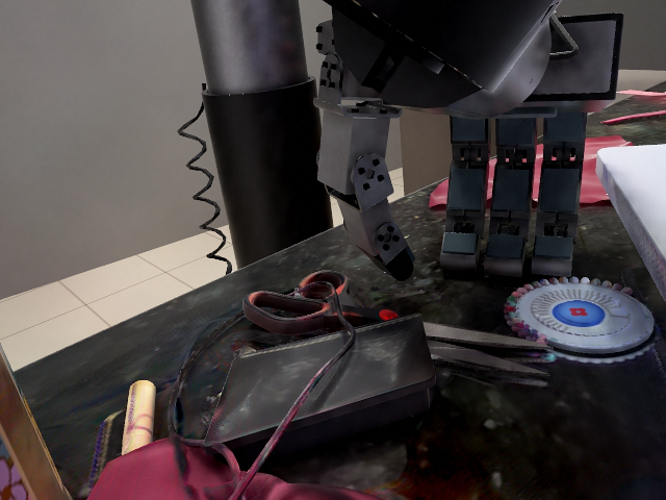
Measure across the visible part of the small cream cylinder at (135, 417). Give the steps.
True size ≈ 1.3 cm
Opposite edges: (125, 417), (153, 419)
Apparent size = √((153 − 125)² + (419 − 417)²) = 28 px
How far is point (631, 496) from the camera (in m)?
0.212
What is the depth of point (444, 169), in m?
1.329
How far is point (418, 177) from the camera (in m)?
1.417
